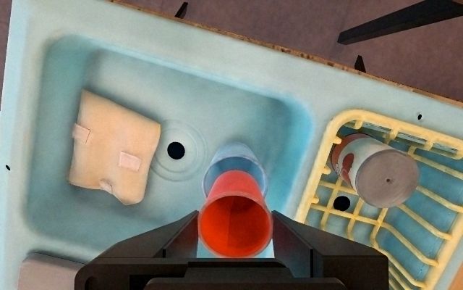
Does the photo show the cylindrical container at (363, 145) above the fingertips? Yes.
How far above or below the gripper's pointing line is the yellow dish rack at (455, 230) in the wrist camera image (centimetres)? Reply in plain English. Should be 2.2 centimetres down.
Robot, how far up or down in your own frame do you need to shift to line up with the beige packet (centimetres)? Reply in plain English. Approximately 5.6 centimetres up.
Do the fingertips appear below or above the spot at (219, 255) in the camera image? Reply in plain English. In the camera image, the fingertips are above the spot at (219, 255).
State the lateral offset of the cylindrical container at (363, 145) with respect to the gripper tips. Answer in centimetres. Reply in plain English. Just about 10.2 centimetres right.
